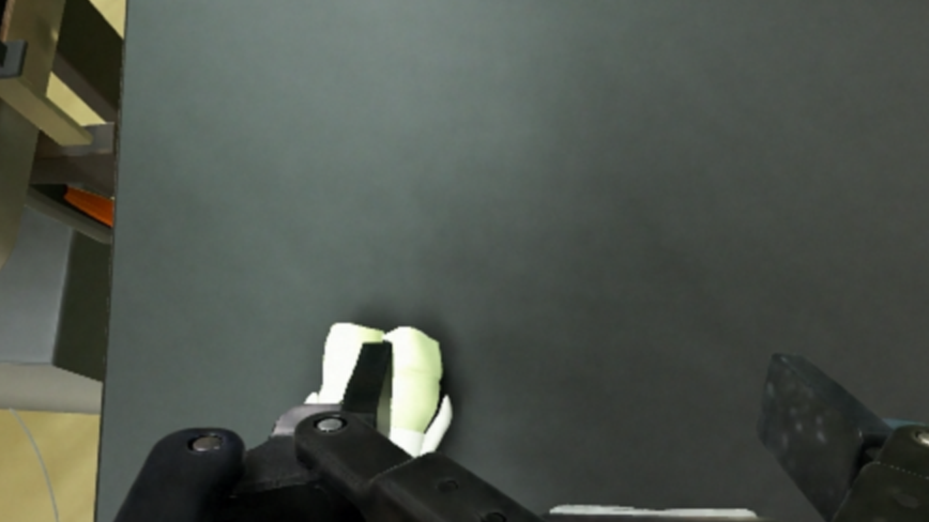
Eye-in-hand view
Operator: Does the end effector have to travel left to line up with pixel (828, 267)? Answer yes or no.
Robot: No
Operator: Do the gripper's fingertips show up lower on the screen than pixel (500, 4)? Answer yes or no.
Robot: Yes
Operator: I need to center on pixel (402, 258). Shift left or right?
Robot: Left
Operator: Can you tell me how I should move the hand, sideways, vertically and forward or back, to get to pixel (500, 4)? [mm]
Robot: Left: 9 mm, then up: 92 mm, then forward: 158 mm
